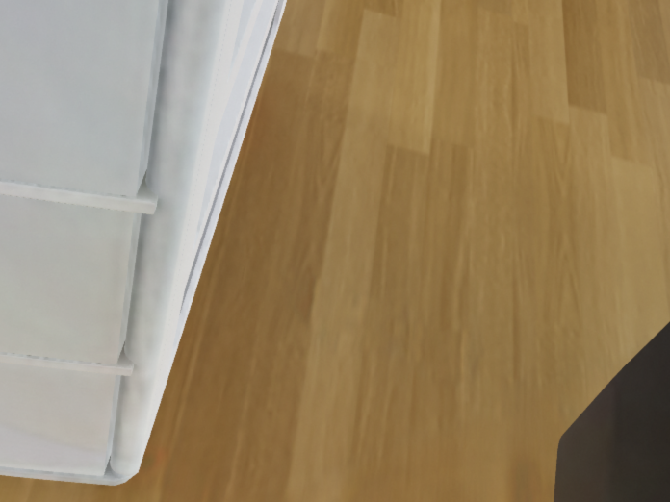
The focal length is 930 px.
[request] Which is farther out, the surface at 203,244 or the surface at 408,50? Format: JSON
[reply] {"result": "surface at 408,50"}
[request] distance camera the surface at 366,319
Report lengths in cm. Format: JSON
[reply] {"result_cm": 48.6}
[request] Is the surface at 630,327 set back farther from the camera than the surface at 287,393? Format: JSON
[reply] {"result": true}
[request] Determine the distance from the surface at 630,327 to the surface at 408,50. Report lengths in cm. Format: JSON
[reply] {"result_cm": 23.4}
[request] Is the surface at 274,414 more than 30 centimeters from where the picture was taken? Format: JSON
[reply] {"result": true}
[request] Where along the depth axis is the surface at 503,432, counting from the camera in cm? Format: JSON
[reply] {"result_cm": 46.5}
